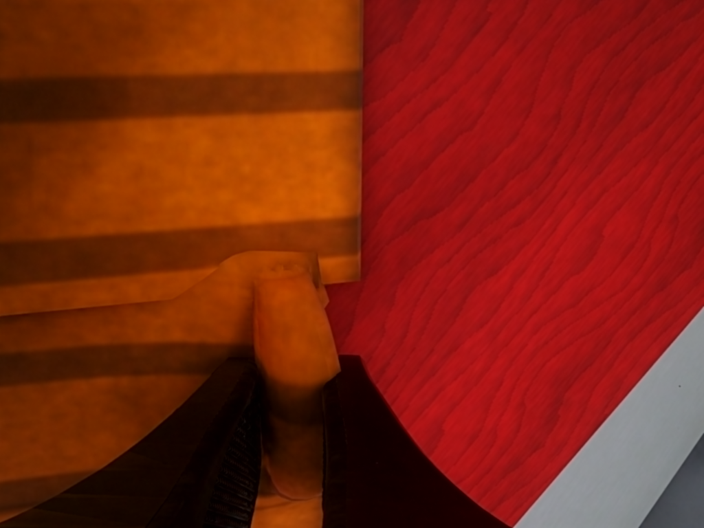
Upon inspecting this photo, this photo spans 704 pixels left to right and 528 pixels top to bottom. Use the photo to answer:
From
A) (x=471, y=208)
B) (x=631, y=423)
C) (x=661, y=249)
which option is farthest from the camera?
(x=631, y=423)

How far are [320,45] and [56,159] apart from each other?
4.5 centimetres

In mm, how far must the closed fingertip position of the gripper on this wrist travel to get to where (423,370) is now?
48

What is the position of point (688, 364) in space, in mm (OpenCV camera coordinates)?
(170, 51, 358)

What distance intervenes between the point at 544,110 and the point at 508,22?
0.02 m

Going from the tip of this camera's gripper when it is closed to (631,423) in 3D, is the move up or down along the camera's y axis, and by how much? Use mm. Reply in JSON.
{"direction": "down", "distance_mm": 55}

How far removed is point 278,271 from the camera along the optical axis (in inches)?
4.84

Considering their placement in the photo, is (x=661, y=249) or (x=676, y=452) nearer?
(x=661, y=249)

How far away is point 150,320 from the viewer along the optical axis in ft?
0.41

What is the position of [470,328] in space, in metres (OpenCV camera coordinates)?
(0.029, 0.016, 0.172)

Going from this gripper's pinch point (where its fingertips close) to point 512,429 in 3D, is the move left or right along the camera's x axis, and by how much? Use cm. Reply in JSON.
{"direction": "right", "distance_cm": 5.3}

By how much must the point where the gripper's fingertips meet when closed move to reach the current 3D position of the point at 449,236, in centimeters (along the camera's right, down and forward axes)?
(3.3, -3.2, 3.1)

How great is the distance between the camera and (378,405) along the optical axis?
10.5 cm

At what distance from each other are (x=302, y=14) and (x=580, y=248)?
99 mm

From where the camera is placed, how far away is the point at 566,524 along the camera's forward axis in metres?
0.36

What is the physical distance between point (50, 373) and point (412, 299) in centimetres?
7.8

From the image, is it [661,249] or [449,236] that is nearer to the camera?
[449,236]

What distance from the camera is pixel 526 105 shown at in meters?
0.16

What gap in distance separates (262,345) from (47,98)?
5.1 cm

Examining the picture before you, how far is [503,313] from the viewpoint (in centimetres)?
17.4

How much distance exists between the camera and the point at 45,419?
0.425 feet

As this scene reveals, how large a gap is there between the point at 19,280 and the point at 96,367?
0.87 inches

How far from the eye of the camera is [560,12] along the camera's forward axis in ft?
0.51

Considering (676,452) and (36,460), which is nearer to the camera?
(36,460)

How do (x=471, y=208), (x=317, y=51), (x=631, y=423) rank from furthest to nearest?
(x=631, y=423) > (x=471, y=208) > (x=317, y=51)

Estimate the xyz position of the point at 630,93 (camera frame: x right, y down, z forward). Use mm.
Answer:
(66, -40, 168)

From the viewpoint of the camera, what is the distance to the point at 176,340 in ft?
0.42
